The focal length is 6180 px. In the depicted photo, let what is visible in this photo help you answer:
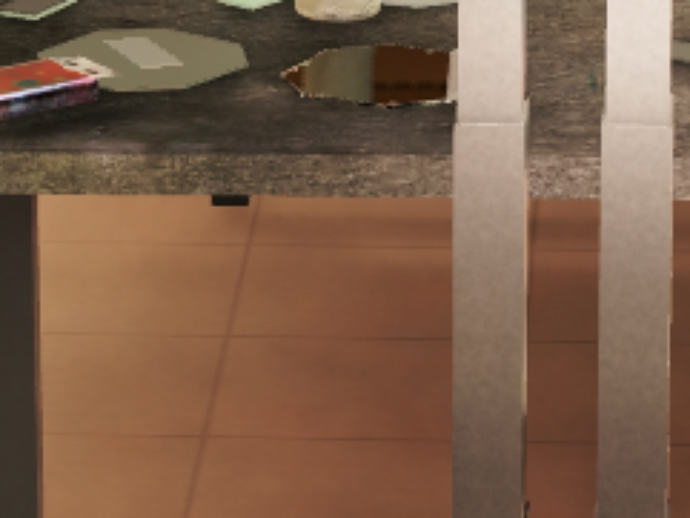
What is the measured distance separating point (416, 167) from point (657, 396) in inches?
14.31

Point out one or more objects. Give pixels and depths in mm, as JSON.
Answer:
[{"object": "small red box", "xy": [67, 78], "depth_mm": 4404}]

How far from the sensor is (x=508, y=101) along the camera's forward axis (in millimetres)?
3944

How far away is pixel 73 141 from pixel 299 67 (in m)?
0.23

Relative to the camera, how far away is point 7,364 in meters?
4.51

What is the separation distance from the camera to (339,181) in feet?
14.09

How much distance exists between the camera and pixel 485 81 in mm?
3941

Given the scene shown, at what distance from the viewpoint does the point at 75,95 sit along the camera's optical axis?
14.446 feet

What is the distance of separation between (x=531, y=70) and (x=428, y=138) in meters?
0.18

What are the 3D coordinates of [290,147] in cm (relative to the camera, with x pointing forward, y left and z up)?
(430.8, 3.8, 7.8)

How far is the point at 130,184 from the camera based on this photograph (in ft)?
14.11

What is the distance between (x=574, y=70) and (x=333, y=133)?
23.2cm

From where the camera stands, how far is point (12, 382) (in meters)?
4.52

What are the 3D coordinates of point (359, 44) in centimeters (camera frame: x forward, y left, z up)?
(455.0, -1.0, 15.8)

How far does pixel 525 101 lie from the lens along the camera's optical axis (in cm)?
399.5
